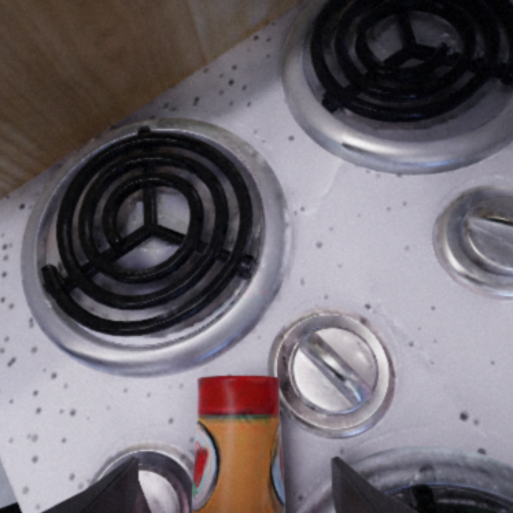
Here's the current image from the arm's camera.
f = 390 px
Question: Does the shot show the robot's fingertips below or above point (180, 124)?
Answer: below

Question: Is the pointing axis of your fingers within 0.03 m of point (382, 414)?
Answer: nope

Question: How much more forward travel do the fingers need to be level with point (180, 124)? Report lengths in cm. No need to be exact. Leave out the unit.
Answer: 5

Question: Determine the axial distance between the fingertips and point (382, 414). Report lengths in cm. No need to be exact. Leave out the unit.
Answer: 2

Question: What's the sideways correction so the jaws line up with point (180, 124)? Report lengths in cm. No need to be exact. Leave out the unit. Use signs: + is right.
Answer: -3

